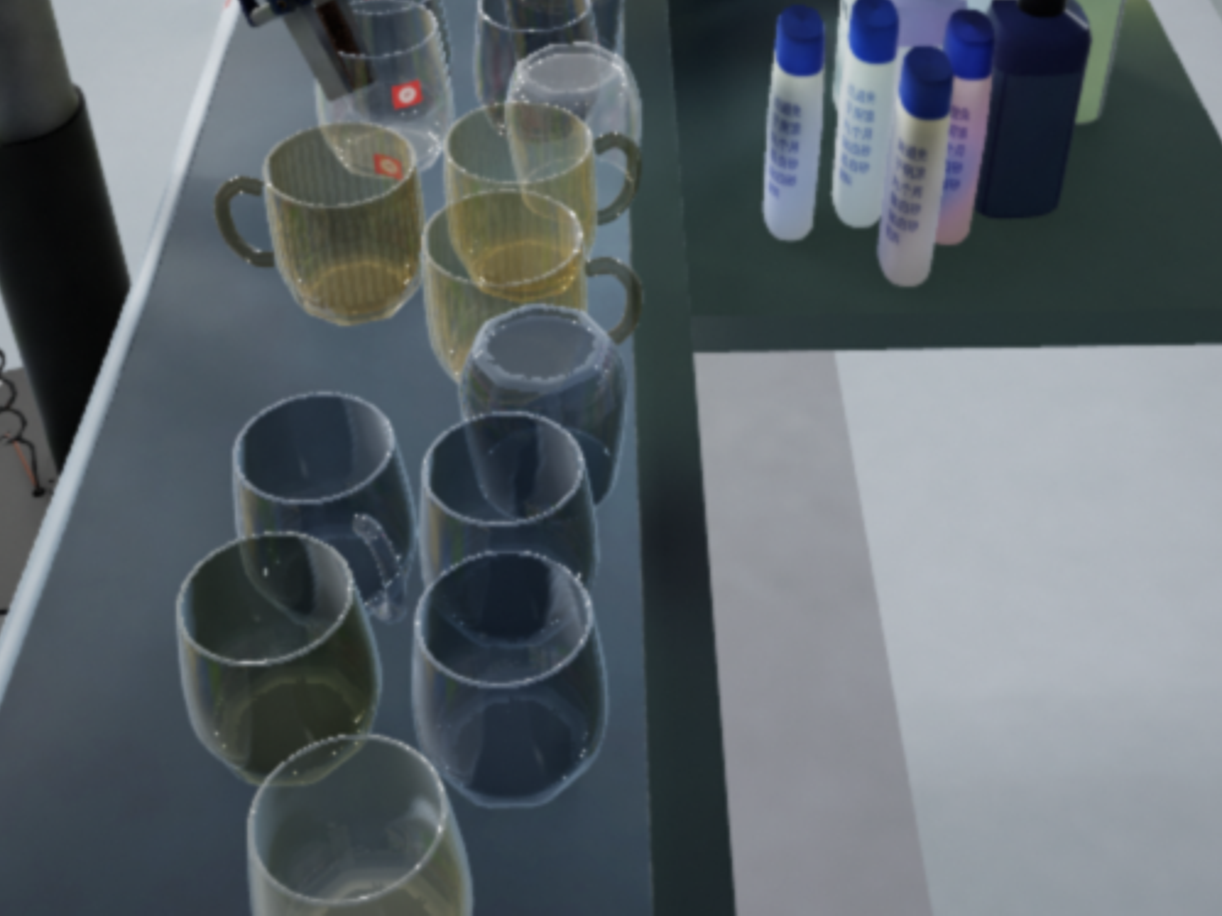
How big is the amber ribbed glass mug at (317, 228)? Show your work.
Real span ≈ 12.1 cm
Endpoints: (228, 246), (423, 207)
Span in pixels = √((423 − 228)² + (246 − 207)²) = 199 px
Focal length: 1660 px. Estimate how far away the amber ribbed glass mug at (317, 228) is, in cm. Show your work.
Depth = focal length × real span / span in pixels = 1660 × 12.1 / 199 = 100.9 cm
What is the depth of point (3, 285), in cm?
206.2
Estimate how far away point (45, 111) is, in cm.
191.7
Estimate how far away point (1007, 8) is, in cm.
104.3
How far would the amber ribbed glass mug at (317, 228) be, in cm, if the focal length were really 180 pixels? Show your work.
Depth = focal length × real span / span in pixels = 180 × 12.1 / 199 = 10.9 cm
